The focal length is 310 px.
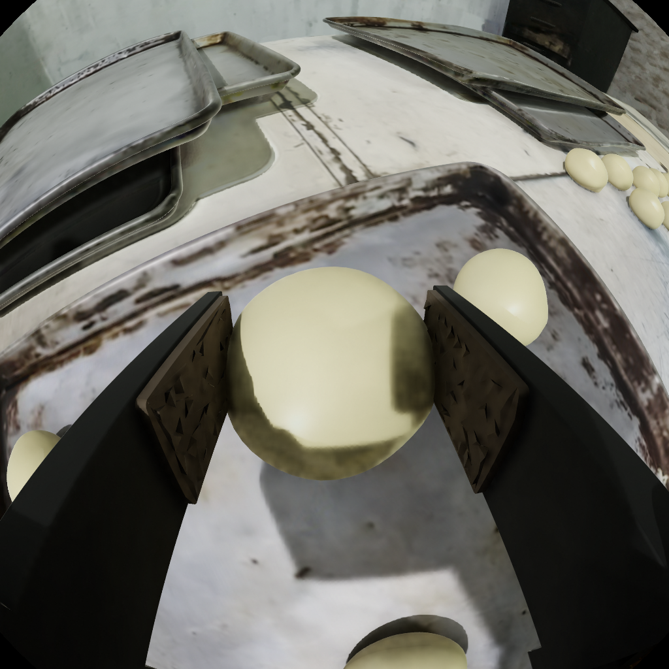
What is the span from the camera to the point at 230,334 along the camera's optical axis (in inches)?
2.99

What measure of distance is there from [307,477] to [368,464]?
0.015 meters

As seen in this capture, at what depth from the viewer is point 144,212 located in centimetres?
21.3

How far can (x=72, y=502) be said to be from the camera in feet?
0.066

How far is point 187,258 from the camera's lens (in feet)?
0.537

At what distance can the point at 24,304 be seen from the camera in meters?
0.173

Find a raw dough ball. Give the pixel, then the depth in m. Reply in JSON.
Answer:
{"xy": [619, 181], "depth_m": 0.251}

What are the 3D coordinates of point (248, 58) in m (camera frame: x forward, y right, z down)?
(0.326, -0.131, -0.422)

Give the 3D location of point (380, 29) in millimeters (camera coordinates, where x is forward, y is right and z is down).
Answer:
(448, 104, -688)

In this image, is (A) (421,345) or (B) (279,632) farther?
(B) (279,632)

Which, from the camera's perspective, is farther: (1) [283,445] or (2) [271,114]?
(2) [271,114]

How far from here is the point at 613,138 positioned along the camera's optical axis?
34.4 cm

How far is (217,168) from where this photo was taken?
0.236 meters

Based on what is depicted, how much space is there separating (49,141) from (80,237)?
185mm

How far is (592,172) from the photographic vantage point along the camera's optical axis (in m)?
0.227

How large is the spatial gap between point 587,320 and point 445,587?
0.188m

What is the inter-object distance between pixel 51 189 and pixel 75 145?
0.135 meters

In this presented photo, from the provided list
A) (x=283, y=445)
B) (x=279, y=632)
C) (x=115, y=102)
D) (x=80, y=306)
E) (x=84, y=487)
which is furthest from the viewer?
(x=115, y=102)
